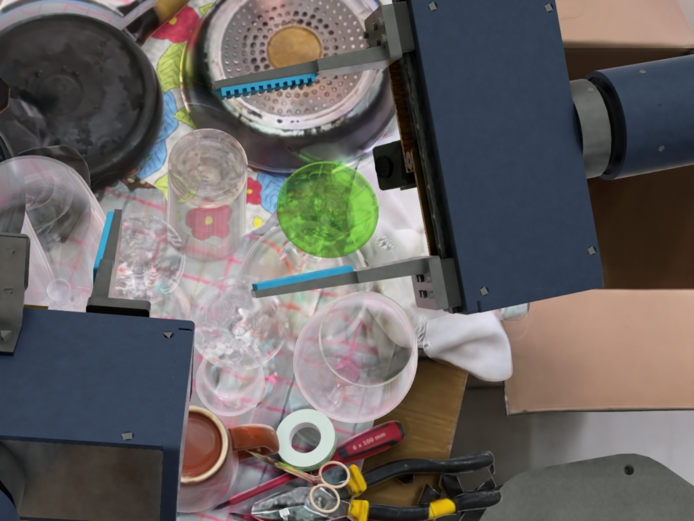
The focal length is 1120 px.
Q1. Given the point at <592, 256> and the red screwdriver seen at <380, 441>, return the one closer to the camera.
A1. the point at <592, 256>

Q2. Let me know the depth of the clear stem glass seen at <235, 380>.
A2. about 85.1 centimeters

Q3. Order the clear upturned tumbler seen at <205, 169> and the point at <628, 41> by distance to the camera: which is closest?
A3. the clear upturned tumbler seen at <205, 169>

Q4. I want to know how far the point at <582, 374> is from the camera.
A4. about 125.5 centimeters

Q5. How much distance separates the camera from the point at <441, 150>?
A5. about 54.1 centimeters

